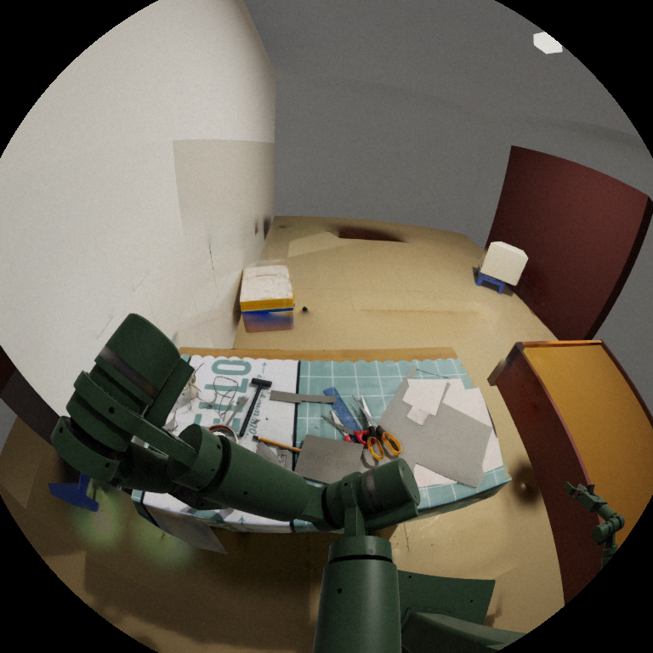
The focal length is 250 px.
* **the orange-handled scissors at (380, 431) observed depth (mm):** 510
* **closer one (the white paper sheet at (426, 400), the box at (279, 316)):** white paper sheet
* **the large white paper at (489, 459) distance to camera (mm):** 456
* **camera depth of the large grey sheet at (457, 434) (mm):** 515
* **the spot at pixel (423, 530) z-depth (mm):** 911
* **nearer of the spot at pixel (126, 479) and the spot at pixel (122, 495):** spot at pixel (126, 479)
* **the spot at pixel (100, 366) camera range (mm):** 117
